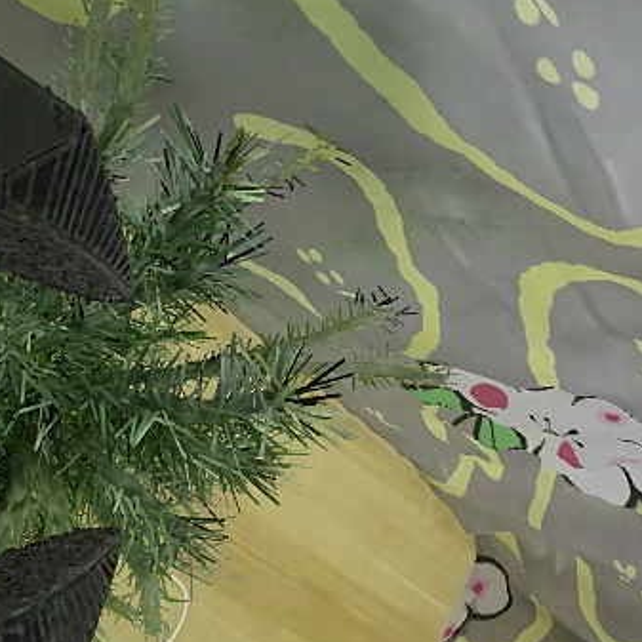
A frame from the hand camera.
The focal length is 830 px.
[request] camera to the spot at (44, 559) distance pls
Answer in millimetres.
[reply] 172 millimeters
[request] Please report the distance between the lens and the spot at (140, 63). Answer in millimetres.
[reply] 236 millimeters
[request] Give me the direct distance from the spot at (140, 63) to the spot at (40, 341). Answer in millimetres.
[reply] 94 millimeters
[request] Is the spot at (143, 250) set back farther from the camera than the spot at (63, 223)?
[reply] yes
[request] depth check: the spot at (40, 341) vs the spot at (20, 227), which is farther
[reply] the spot at (40, 341)
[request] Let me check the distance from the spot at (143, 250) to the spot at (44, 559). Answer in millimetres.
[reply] 110 millimeters
